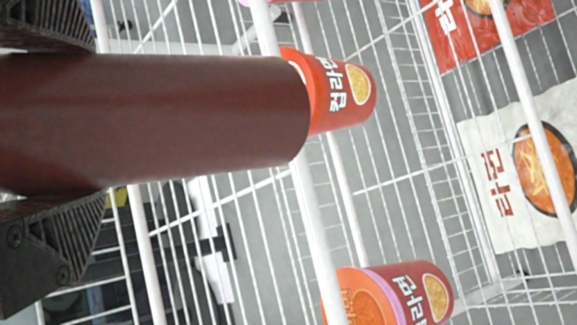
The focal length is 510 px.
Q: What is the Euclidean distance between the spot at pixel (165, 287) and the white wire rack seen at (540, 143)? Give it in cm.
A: roughly 161.8 cm
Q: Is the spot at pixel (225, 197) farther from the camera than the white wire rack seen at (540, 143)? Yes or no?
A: yes
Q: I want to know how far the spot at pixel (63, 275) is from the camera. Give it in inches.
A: roughly 5.9 in
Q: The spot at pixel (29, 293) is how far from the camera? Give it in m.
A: roughly 0.132 m
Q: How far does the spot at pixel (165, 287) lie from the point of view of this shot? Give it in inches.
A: roughly 72.4 in
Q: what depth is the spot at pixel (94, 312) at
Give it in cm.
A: roughly 176.2 cm
